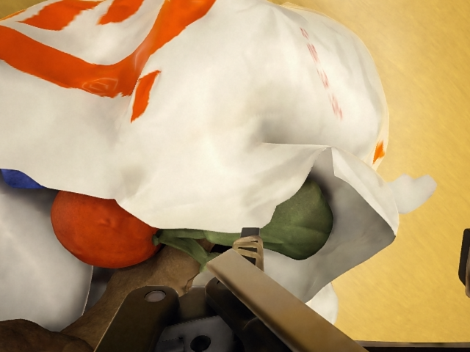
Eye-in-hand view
Prompt: Figure out the three-component gripper-frame offset to the spot at pixel (x=34, y=140).
Response: 166 millimetres left, 26 millimetres up, 69 millimetres forward

Prompt: To center the gripper's aim on the spot at pixel (x=342, y=17), which vertical direction in the camera picture?
Response: Up

Prompt: How far must you still advance to be level with the spot at pixel (x=47, y=224)?
Response: About 113 millimetres

Prompt: Give me the side offset to the spot at pixel (x=47, y=224), measured from the fingertips.
Response: 194 millimetres left

